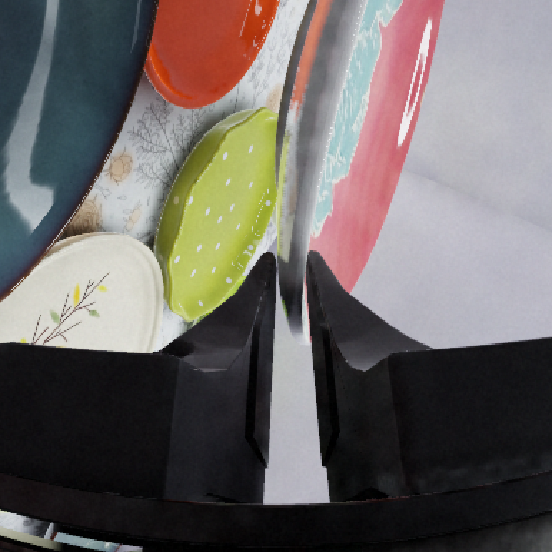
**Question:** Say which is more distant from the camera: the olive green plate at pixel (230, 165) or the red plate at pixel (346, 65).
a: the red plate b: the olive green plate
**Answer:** b: the olive green plate

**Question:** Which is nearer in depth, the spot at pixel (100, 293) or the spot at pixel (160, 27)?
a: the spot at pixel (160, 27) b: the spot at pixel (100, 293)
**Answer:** a: the spot at pixel (160, 27)

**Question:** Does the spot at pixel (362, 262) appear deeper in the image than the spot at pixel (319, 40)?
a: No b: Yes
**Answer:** b: Yes

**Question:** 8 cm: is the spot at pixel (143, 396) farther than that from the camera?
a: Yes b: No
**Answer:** b: No

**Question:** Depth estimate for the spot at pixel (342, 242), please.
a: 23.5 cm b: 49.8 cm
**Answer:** a: 23.5 cm

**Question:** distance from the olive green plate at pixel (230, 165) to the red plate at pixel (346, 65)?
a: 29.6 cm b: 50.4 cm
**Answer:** a: 29.6 cm

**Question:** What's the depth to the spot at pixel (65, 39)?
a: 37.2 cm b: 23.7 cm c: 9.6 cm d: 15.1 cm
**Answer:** d: 15.1 cm

